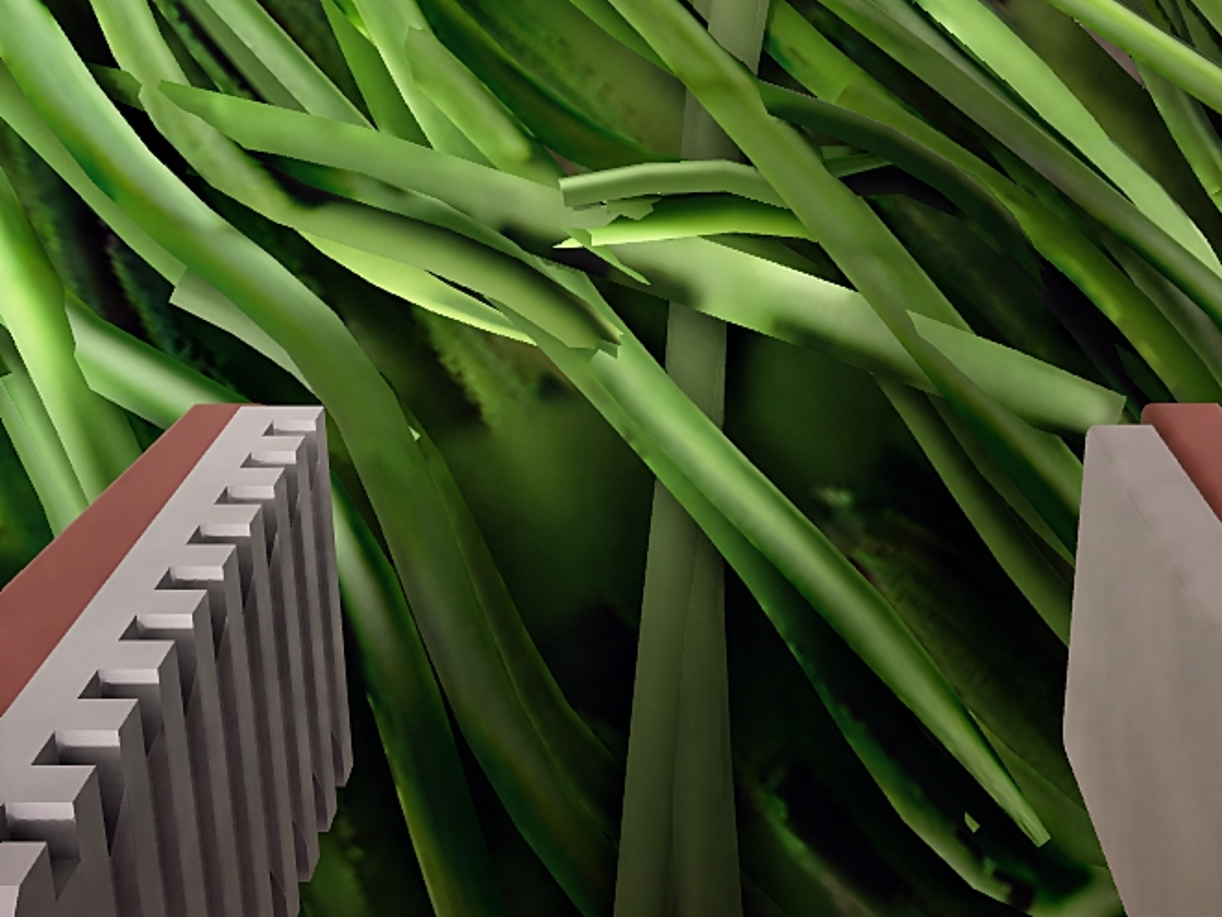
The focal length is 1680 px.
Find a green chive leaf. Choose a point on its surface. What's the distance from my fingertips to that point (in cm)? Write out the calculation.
Where the fingertips would meet: pixel (706, 585), depth ≈ 8.5 cm
Green chive leaf: pixel (692, 283), depth ≈ 14.4 cm
Ahead = object depth - fingertip depth = 14.4 - 8.5 = 5.9 cm
Right of the fingertips ≈ -0.1 cm
Down from the fingertips ≈ -1.9 cm
Straight-line distance = √(ahead² + right² + down²) = √(5.9² + (-0.1)² + (-1.9)²) = 6.2 cm
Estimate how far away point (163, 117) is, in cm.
14.7
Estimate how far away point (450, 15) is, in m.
0.16
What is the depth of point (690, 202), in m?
0.14
